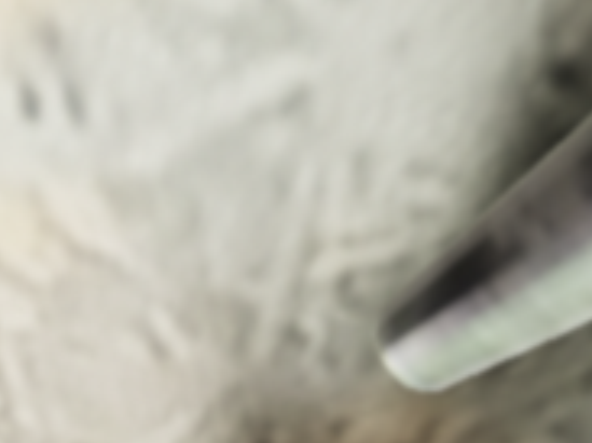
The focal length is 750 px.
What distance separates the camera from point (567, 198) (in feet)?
0.22

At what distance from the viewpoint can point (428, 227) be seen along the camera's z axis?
86mm

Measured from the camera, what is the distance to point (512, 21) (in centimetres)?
7.6

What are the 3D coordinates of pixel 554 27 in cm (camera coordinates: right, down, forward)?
(2.6, -1.9, 7.6)

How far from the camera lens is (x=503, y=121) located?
0.08 m

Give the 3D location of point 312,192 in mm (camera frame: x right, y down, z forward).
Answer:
(2, -3, 86)

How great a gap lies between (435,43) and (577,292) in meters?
0.03

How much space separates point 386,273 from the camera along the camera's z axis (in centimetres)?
8.9

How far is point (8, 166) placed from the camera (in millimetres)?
88

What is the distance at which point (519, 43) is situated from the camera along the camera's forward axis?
0.08 metres

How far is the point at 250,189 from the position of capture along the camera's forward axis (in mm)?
86

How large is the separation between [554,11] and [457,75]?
11 mm

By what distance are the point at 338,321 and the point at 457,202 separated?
2.1cm

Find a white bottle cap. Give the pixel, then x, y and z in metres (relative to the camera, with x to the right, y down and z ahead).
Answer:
(545, 234), at (0.024, 0.001, 0.070)
